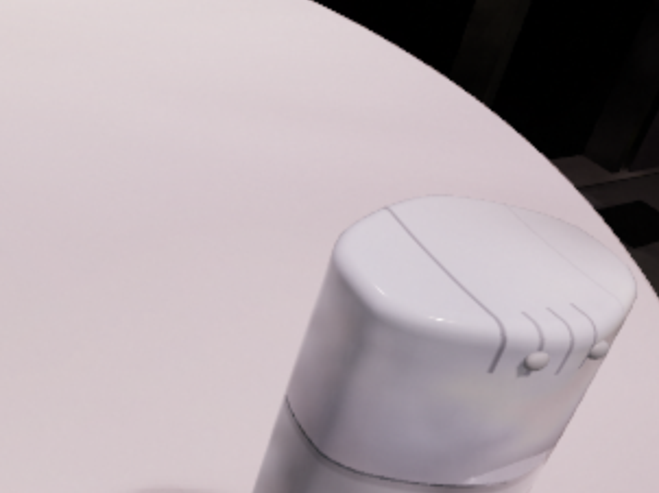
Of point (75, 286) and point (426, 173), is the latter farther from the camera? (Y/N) Y
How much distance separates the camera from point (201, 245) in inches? 11.5
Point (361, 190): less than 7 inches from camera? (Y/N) N
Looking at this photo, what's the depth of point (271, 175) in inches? 14.0
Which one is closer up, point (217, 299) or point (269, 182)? point (217, 299)
